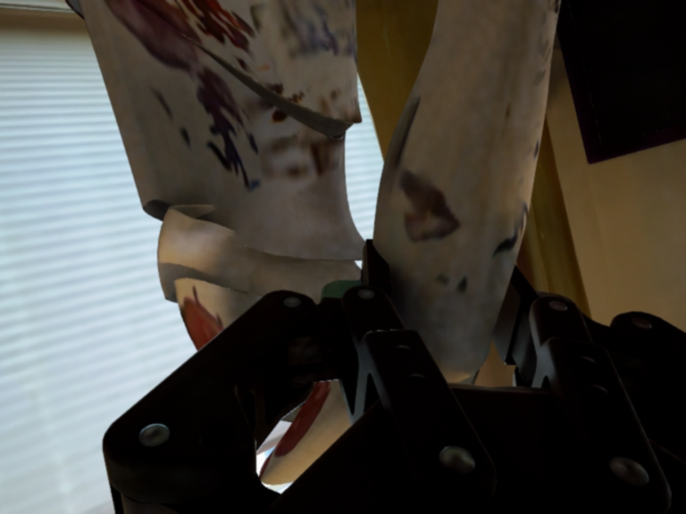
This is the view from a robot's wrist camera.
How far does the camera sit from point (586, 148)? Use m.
1.392m.
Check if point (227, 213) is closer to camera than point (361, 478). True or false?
False.
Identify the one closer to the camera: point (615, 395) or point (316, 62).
Point (615, 395).
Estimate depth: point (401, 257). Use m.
0.143m.
